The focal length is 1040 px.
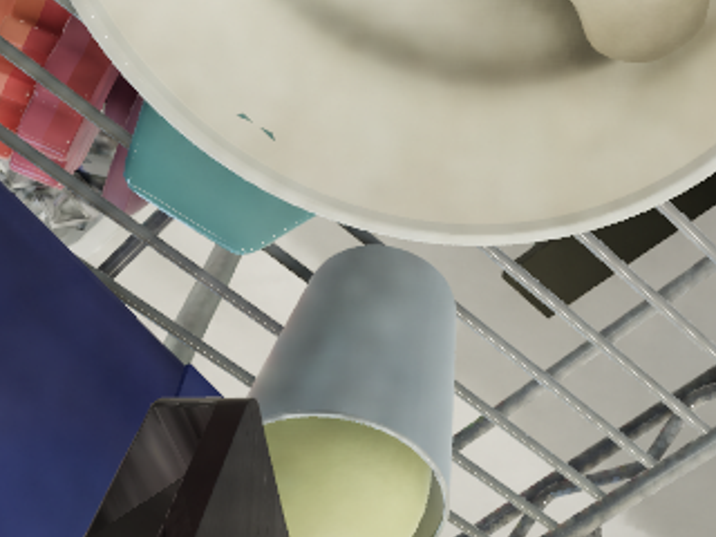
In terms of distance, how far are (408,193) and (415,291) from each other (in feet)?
0.198

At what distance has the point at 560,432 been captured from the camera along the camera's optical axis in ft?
4.132

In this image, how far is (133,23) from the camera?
0.176 metres

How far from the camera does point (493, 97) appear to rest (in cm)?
21.8

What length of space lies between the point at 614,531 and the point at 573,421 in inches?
8.05

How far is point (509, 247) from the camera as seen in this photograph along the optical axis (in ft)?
3.651

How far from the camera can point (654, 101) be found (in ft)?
0.624

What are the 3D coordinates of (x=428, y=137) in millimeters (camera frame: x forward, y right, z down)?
(205, 15, -26)

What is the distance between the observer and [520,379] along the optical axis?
1220 mm

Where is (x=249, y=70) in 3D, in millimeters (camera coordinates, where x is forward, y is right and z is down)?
(197, -18, -37)

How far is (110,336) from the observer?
273mm

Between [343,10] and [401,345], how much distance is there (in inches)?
2.87

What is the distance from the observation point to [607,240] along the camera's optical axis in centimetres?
99.5

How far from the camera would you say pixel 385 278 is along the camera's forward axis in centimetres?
24.7

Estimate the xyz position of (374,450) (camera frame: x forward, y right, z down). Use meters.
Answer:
(0.209, 0.005, 0.036)
